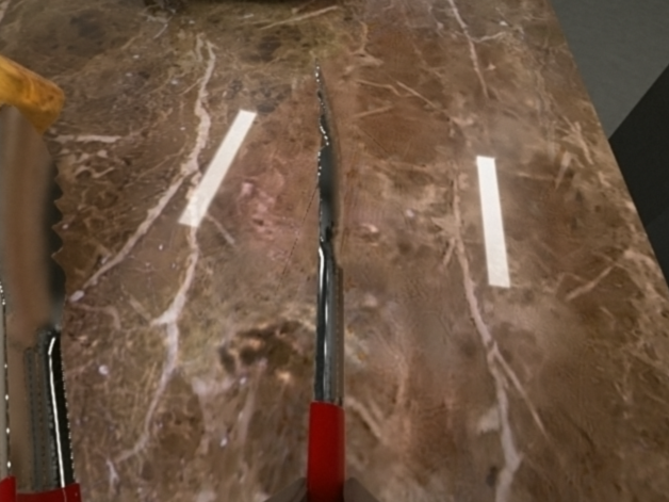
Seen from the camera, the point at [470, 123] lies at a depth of 31.6 cm.
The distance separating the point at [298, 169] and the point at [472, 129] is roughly 14.0 cm.
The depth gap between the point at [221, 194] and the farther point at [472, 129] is 5.3 cm.
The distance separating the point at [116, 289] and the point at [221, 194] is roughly 7.9 cm.
